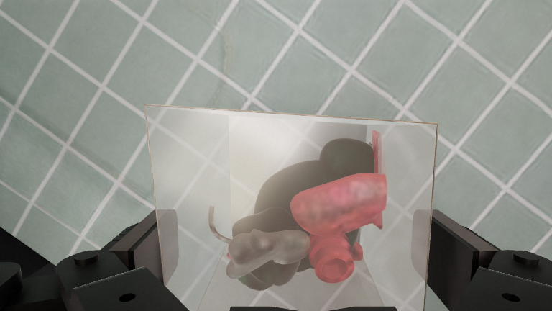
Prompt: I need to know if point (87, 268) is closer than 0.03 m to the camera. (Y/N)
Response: N.

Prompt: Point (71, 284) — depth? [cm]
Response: About 6.8 cm.

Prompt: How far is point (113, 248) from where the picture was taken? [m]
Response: About 0.087 m.

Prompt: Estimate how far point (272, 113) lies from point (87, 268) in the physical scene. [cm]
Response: About 5.8 cm.

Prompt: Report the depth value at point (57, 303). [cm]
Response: About 7.2 cm.

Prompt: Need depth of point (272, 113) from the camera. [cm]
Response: About 9.5 cm.

